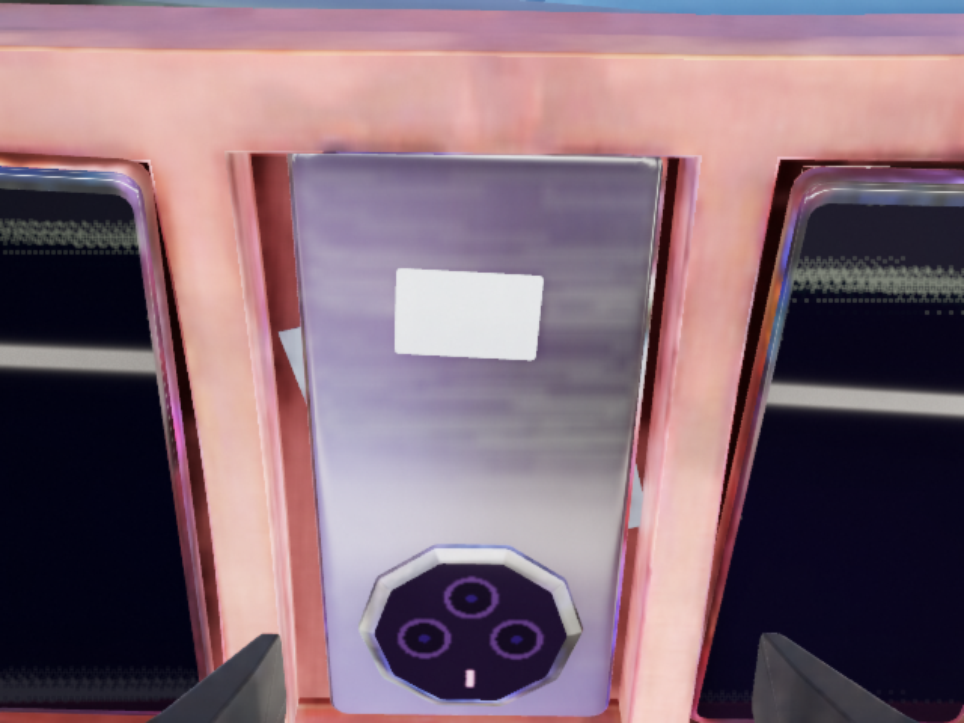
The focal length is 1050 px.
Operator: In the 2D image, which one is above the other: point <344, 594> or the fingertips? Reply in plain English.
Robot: Point <344, 594> appears above the fingertips in the 2D image.
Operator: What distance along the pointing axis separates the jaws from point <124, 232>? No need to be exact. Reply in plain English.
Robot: 7 cm forward.
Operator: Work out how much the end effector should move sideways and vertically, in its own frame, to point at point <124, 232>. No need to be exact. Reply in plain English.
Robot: The alignment correction needed for point <124, 232> in the tool frame is 8 cm left and 5 cm up.
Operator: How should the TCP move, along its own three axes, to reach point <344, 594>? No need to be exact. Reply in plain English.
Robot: It's 4 cm left, 6 cm down and 10 cm forward in the gripper's frame.
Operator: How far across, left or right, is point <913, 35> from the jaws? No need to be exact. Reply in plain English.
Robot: Maybe 8 cm right.
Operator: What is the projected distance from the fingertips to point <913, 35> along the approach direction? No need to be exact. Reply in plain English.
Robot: 9 cm from the fingertips.
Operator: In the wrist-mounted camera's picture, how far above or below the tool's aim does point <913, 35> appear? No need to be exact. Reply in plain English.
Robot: I'd say 8 cm up.
